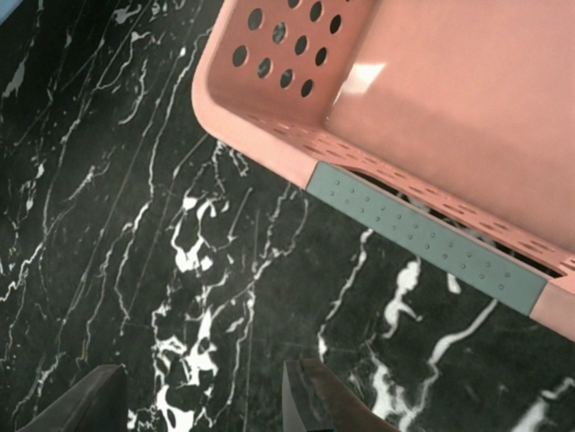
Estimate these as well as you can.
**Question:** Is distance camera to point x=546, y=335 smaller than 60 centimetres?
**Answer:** yes

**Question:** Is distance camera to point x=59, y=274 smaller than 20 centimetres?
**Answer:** no

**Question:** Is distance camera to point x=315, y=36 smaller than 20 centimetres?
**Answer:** no

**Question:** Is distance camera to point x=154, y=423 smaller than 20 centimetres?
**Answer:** no

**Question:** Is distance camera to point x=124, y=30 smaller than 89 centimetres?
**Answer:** yes

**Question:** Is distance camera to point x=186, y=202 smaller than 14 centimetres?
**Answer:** no

